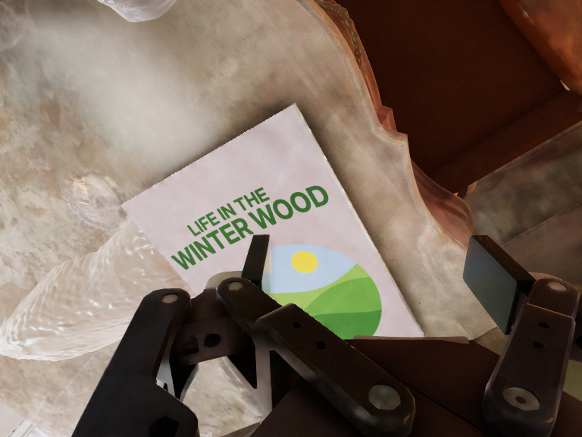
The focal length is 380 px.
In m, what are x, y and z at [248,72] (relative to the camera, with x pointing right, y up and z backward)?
(-0.028, 0.097, -0.256)

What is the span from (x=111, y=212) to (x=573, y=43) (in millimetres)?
425

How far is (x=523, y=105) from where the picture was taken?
427 mm

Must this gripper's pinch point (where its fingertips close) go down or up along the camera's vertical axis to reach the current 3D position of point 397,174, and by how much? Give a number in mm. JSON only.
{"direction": "up", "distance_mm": 43}

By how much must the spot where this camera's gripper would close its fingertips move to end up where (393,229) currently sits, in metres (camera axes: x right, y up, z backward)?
(0.045, 0.004, -0.114)

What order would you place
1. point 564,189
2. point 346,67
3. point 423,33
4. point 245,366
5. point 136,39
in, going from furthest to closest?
point 564,189
point 423,33
point 136,39
point 346,67
point 245,366

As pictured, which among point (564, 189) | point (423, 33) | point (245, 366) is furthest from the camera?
point (564, 189)

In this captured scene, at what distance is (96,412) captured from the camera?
7.5 cm

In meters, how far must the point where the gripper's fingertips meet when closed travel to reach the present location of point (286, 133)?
0.108

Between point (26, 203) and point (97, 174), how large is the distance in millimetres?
93

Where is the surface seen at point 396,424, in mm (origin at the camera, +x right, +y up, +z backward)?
(19, -36, -67)

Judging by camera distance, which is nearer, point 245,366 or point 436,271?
point 245,366

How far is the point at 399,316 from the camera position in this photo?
0.312 metres

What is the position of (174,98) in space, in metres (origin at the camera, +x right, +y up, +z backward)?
(-0.084, 0.087, -0.276)

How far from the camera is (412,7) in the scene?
1.338 feet

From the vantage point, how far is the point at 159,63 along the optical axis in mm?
266

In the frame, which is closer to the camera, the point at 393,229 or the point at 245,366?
the point at 245,366

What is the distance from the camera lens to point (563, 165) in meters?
0.683

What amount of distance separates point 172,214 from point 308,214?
0.103 metres

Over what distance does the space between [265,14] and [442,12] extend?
259mm

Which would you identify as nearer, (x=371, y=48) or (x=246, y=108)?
(x=246, y=108)

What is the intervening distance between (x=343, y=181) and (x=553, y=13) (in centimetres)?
23.6

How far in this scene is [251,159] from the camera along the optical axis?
26.1 centimetres

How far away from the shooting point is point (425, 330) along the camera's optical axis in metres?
0.324

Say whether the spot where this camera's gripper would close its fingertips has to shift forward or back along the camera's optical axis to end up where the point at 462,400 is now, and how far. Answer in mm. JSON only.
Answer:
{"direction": "back", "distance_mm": 94}

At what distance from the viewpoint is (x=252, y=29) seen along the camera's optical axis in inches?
9.55

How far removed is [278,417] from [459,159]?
0.448 metres
